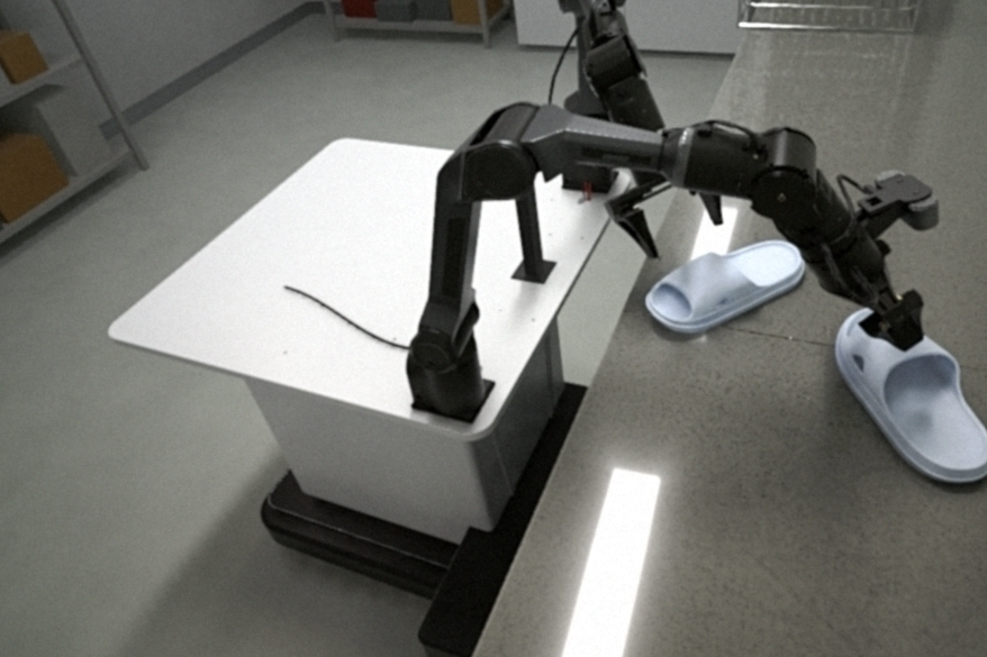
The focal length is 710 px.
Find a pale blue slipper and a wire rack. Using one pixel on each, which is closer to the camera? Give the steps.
Pale blue slipper: pixel (934, 423), depth ≈ 72.9 cm
Wire rack: pixel (913, 20), depth ≈ 149.5 cm
Depths: 72.9 < 149.5
Answer: pale blue slipper
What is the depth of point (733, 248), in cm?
100.8
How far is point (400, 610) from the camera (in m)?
1.544
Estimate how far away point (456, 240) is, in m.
0.769
